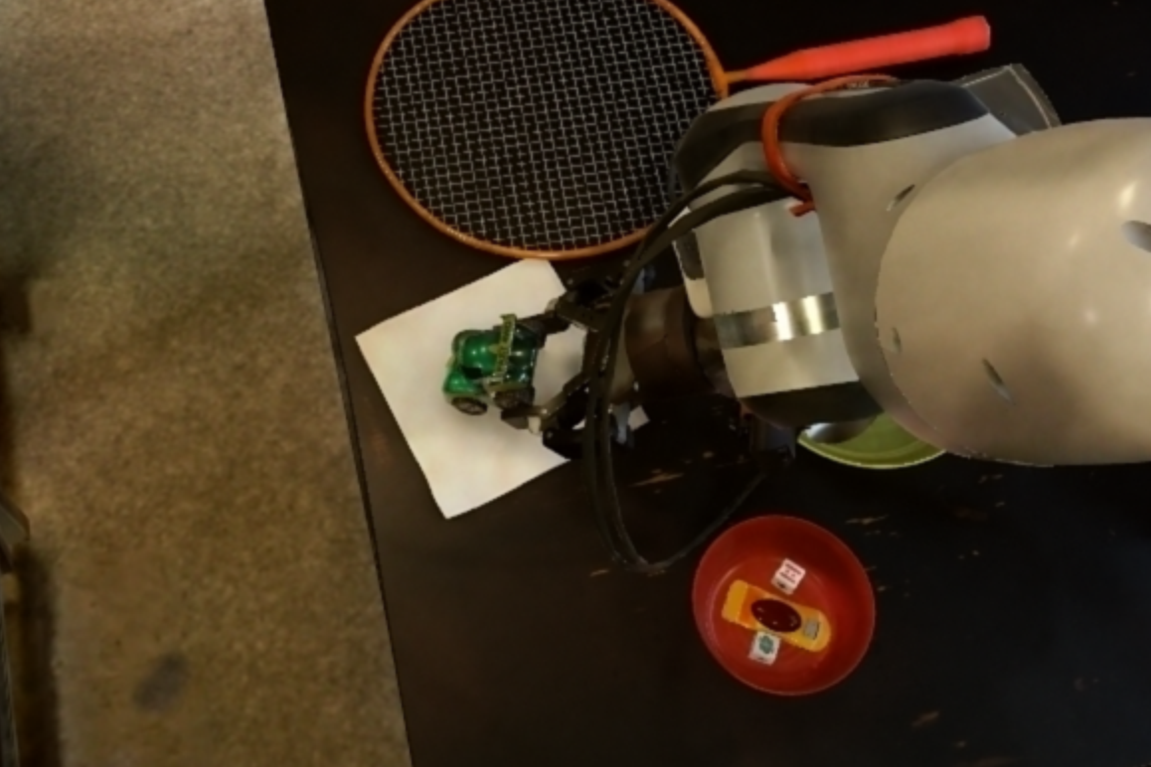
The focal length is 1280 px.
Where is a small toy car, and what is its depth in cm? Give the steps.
Location: (758, 614)
Edge pixels: (727, 598), (828, 637)
Span in pixels = sqrt((828 - 727)**2 + (637 - 598)**2) = 108 px
Physical span ~ 7.3 cm
Depth = focal length * physical span / span in pixels = 1280 * 7.3 / 108 = 86.5 cm
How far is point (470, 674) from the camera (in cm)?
86.2
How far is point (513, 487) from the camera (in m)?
0.915
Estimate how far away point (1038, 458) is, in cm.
39.8
